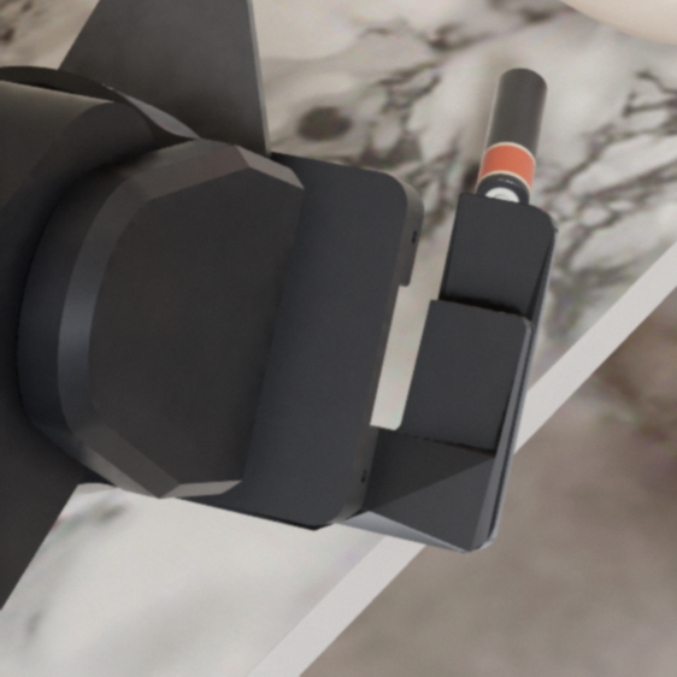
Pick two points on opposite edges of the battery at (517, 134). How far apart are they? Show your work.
Actual span ≈ 1.4 cm
Endpoints: (488, 129), (539, 138)
Apparent span = √((539 - 488)² + (138 - 129)²) = 52 px
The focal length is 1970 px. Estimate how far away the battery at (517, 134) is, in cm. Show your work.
Depth = focal length × actual span / apparent span = 1970 × 1.4 / 52 = 53.0 cm
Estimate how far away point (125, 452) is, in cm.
28.7
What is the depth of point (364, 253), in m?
0.358
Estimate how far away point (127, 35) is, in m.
0.369
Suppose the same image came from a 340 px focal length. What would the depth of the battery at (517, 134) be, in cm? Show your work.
Depth = focal length × actual span / apparent span = 340 × 1.4 / 52 = 9.2 cm
